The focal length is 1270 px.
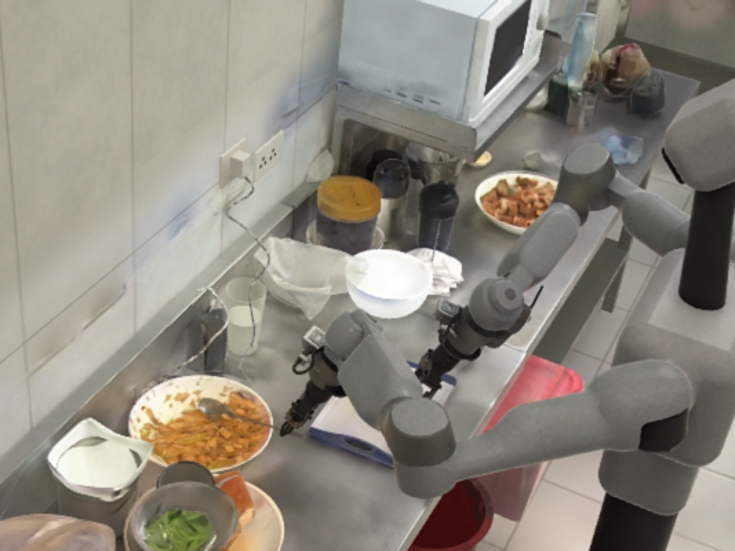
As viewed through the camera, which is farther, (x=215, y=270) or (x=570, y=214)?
(x=215, y=270)

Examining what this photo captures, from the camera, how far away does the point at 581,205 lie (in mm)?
2364

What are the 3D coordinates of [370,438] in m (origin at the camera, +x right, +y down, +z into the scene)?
(0.005, 0.306, 2.387)

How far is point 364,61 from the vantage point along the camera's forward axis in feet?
8.782

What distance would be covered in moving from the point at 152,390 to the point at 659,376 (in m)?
0.996

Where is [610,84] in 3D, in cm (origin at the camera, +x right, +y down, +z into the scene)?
(68.4, -53.8, 358.8)

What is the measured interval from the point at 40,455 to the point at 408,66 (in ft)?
3.603

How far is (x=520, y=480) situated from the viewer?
117.82 inches

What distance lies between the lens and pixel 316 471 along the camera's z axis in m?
2.318

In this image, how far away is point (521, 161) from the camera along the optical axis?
3.297m

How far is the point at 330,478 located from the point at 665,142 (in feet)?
2.871

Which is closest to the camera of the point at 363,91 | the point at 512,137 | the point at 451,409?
the point at 451,409

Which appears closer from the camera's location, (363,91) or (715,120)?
(715,120)

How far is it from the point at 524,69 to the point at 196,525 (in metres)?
1.351

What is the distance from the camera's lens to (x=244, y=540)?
215.6cm

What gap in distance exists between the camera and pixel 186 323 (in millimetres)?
2446

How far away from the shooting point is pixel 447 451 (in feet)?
5.818
